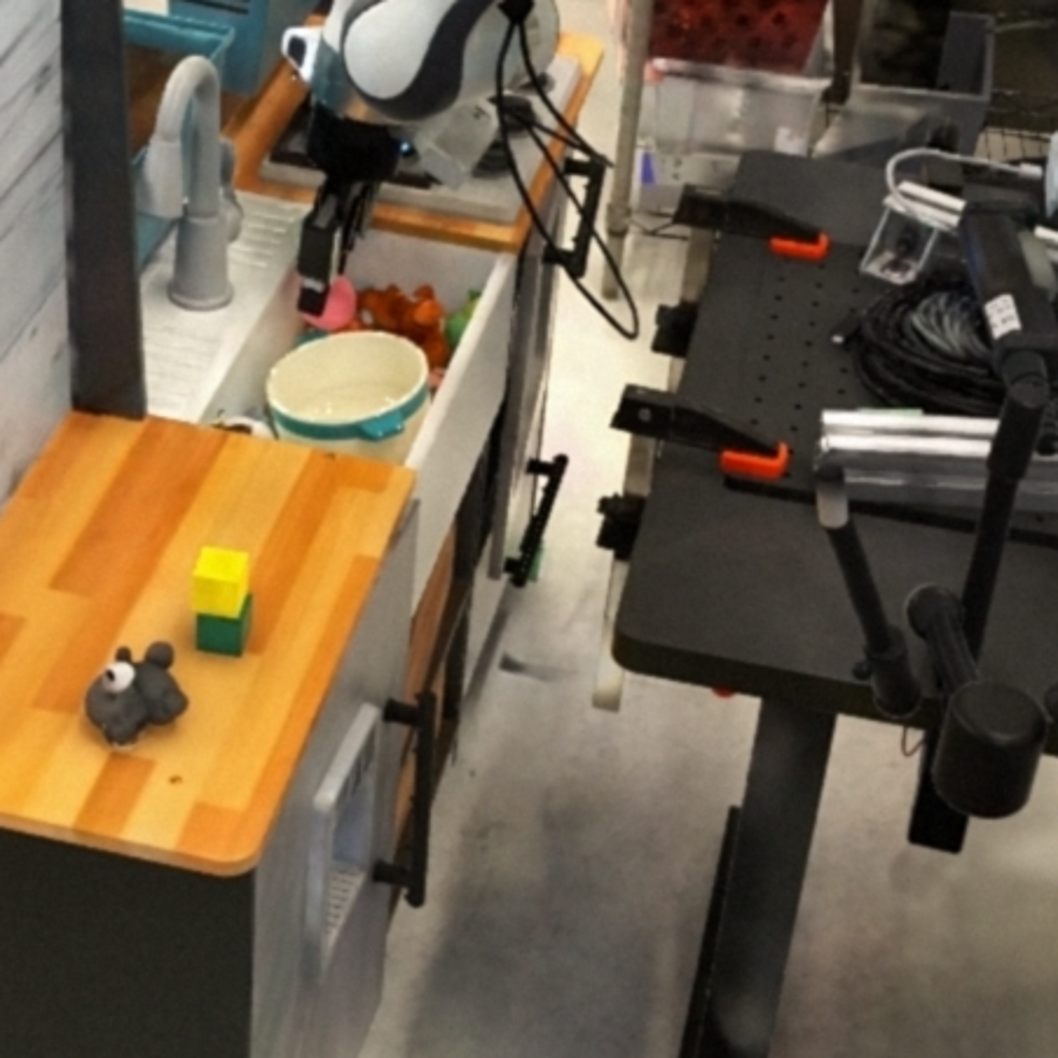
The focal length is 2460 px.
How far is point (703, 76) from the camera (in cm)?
293.7
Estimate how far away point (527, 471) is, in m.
2.399
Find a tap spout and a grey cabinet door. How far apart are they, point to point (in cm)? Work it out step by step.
Tap spout: at (160, 200), depth ≈ 171.6 cm
Grey cabinet door: at (340, 799), depth ≈ 160.8 cm
Offset in the image plane ≈ 41.7 cm
Depth offset = 171.6 - 160.8 = 10.8 cm
Straight-line distance = sqrt(offset in the image plane^2 + depth offset^2) = sqrt(41.7^2 + 10.8^2) = 43.1 cm
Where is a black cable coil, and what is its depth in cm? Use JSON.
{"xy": [977, 373], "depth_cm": 154.4}
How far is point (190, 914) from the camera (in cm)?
149.1
